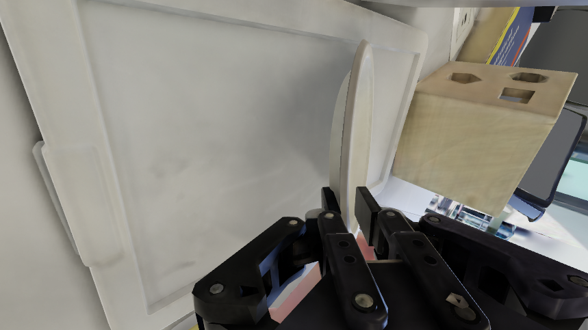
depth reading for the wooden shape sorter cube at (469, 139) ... 296 millimetres
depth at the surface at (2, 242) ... 99 millimetres
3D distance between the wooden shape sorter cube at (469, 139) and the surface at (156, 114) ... 320 millimetres
